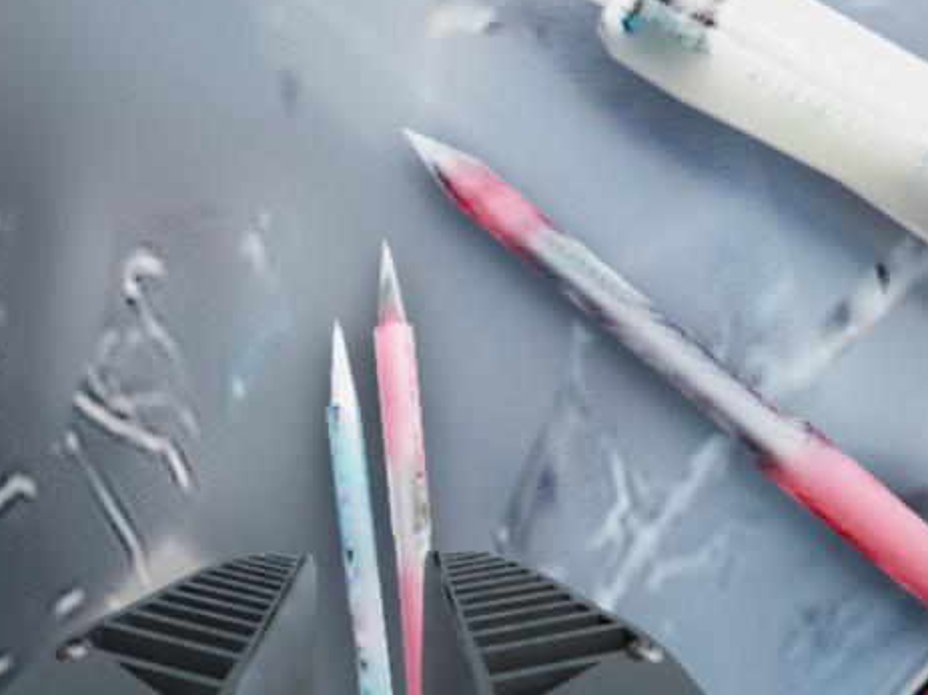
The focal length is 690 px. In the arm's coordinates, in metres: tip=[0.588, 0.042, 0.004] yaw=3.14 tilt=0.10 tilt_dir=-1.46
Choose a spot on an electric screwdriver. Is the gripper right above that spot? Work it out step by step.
Electric screwdriver: at (692, 23)
Where the gripper would land: (374, 570)
Offset right in the picture ≈ 0.061 m
Offset up in the picture ≈ 0.109 m
Picture right, in the arm's axes = (cos(yaw), sin(yaw)) = (cos(3.14), sin(3.14)) = (-1.000, 0.002)
Picture up, in the arm's axes = (-sin(yaw), cos(yaw)) = (-0.002, -1.000)
Move = offset right · picture right + offset up · picture up = 0.061 · (-1.000, 0.002) + 0.109 · (-0.002, -1.000) = (-0.061, -0.109) m
New position = tip + move = (0.588, 0.042) + (-0.061, -0.109) = (0.527, -0.067) m
Length of the move = √((-0.061)² + (-0.109)²) = 0.125 m
Lined up (within 0.02 m)? 0.125 ≥ 0.02, so no
